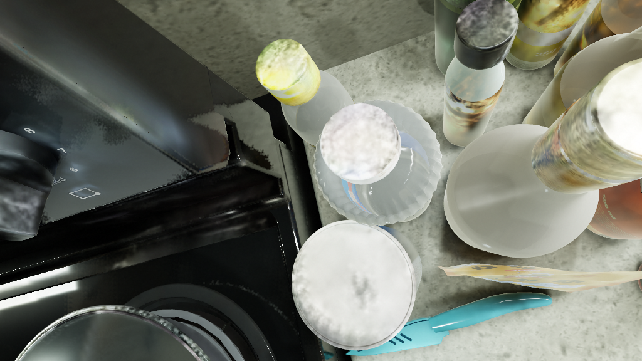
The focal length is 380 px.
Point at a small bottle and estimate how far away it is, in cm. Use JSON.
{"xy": [477, 28], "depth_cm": 19.1}
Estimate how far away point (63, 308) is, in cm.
43.5
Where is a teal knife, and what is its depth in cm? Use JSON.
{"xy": [513, 299], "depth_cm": 33.3}
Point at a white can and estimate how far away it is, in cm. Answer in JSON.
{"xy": [346, 307], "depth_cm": 25.5}
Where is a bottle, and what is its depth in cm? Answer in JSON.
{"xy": [503, 205], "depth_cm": 19.9}
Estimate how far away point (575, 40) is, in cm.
29.9
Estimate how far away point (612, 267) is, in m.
0.326
